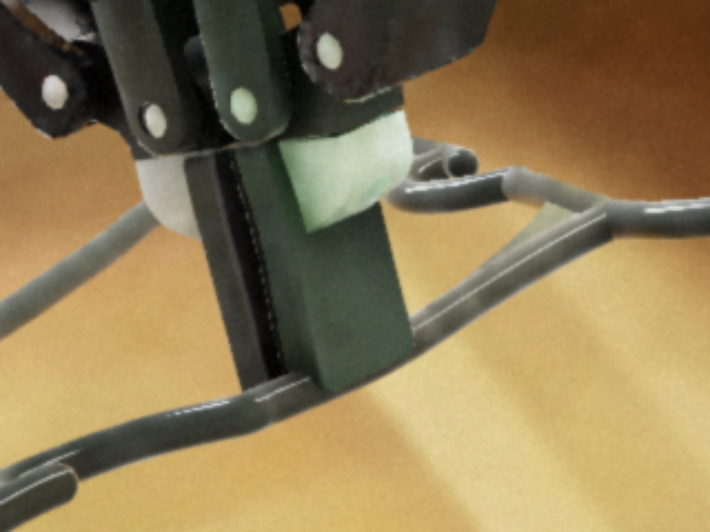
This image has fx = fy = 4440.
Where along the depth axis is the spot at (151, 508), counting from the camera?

about 188 centimetres

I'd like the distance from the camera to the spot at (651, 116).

about 205 centimetres

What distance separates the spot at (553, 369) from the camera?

about 194 centimetres

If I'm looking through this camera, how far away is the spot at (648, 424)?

about 192 centimetres

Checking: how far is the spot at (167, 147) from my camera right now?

about 64 centimetres

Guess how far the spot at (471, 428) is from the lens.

about 192 centimetres

